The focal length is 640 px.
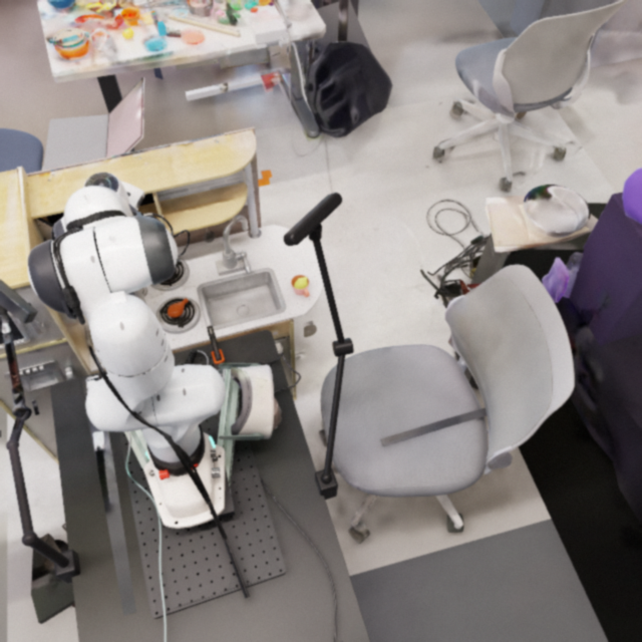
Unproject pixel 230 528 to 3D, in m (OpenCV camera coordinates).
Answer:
(-0.209, 0.476, 1.461)

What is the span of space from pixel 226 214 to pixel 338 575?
3.396ft

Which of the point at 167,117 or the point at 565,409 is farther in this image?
the point at 167,117

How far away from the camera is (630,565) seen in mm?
2105

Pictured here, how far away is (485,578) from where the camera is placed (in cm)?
208.0

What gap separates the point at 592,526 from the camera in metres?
2.174

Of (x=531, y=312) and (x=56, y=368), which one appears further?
(x=56, y=368)

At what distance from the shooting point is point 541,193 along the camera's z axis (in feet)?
7.287

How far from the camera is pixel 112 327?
3.086 ft

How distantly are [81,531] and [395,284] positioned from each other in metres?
1.668

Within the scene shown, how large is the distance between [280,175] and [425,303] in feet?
3.247

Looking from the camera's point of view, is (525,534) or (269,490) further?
(525,534)

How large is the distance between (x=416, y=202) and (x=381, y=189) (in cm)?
18.2

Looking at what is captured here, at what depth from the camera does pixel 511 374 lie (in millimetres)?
1690

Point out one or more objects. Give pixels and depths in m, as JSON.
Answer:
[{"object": "chair", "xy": [424, 390], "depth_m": 1.937}, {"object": "sink", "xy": [236, 290], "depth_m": 2.080}, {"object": "bowl", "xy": [546, 210], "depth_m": 2.217}]

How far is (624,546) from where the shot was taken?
84.18 inches

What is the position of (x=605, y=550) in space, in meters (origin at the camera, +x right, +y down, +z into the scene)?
(0.952, 0.768, 2.130)

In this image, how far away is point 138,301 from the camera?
0.974 metres
